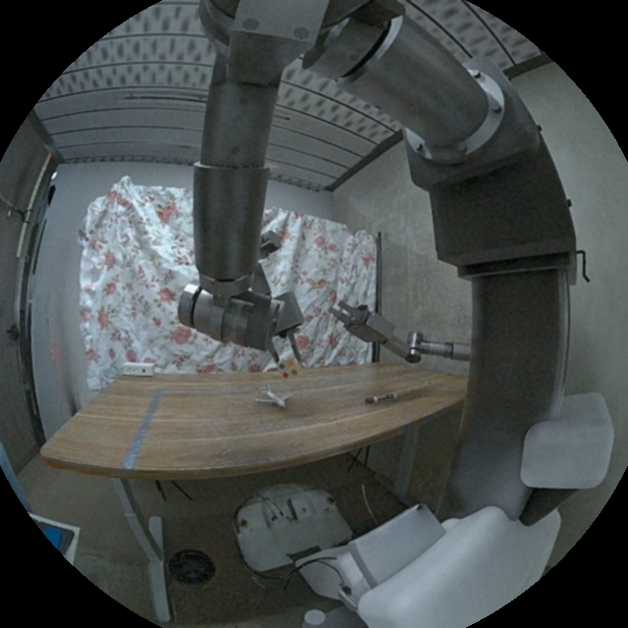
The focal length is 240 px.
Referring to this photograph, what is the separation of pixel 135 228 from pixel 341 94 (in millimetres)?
1298

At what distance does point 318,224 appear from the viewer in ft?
4.191

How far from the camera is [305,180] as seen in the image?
6.576 ft

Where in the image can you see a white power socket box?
[140, 369]

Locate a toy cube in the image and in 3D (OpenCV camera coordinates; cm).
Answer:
(288, 364), at (-6.2, 12.5, 58.3)

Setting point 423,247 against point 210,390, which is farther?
point 423,247

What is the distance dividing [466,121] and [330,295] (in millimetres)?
1183

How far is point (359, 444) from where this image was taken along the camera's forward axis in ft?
1.567

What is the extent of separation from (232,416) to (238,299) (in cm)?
40.3

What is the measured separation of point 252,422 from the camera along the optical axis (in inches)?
21.62

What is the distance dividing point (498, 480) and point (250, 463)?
15.79 inches

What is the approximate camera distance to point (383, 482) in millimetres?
1310

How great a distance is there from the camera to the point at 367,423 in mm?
565

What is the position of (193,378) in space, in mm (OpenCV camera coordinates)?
(-503, 269, 895)

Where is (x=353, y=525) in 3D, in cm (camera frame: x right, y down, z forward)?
(21.6, 115.2, 93.9)

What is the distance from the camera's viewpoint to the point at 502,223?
17.9 cm

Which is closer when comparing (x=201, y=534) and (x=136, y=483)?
(x=201, y=534)

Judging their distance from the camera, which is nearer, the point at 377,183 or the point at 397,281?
the point at 397,281

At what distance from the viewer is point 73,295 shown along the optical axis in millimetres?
1154
